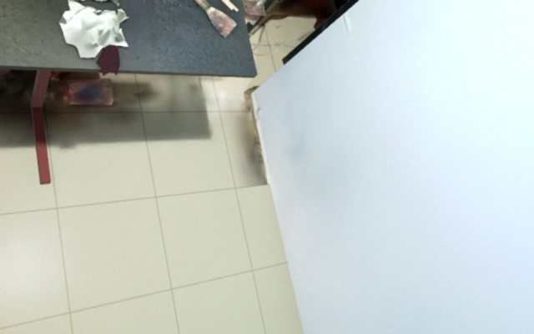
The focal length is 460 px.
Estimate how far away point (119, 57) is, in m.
1.175
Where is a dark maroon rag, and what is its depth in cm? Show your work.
Position in the image: (107, 65)
Opposite edges: (108, 46), (108, 73)
Size in the image = 73 - 46 = 27 px
Real size ≈ 6.9 cm
Distance from the camera = focal length · real size / size in the image = 460 · 6.9 / 27 = 117.6 cm
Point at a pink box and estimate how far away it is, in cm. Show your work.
Position in the image: (103, 88)
Opposite edges: (66, 91), (112, 91)
Size in the image = 112 - 66 = 46 px
Real size ≈ 18.7 cm
Distance from the camera = focal length · real size / size in the image = 460 · 18.7 / 46 = 187.0 cm
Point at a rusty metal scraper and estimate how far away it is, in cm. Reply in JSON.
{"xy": [223, 24], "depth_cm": 138.3}
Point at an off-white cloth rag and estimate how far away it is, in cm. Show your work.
Position in the image: (87, 28)
Opposite edges: (61, 28), (121, 30)
Size in the image = √((121 - 61)² + (30 - 28)²) = 60 px
Real size ≈ 14.7 cm
Distance from the camera = focal length · real size / size in the image = 460 · 14.7 / 60 = 112.7 cm
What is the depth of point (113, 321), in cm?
178.5
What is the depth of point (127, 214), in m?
1.930
